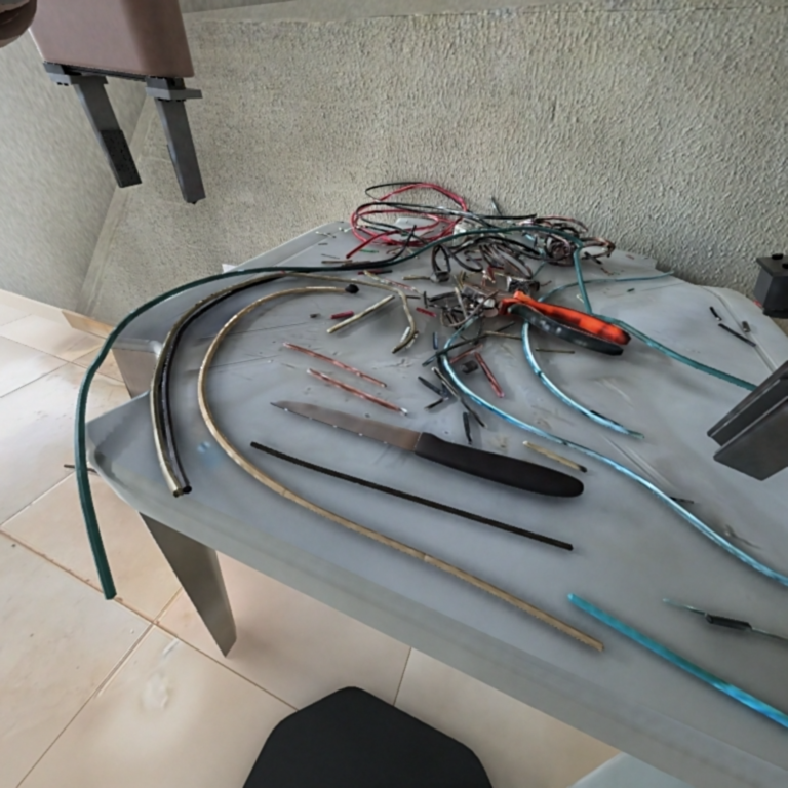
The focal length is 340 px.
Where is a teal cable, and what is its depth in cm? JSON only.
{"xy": [108, 587], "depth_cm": 20.8}
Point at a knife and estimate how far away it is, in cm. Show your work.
Location: (508, 468)
Edge pixels: (269, 402), (582, 492)
Size in the image = sqrt((582 - 269)^2 + (492 - 402)^2) = 326 px
True size ≈ 23.1 cm
Distance from the camera = focal length * true size / size in the image = 340 * 23.1 / 326 = 24.1 cm
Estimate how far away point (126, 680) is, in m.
0.663
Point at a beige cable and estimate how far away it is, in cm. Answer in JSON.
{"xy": [565, 629], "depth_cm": 16.3}
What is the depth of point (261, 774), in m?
0.552
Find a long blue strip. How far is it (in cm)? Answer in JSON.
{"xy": [685, 514], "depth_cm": 21.2}
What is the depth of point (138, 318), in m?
0.361
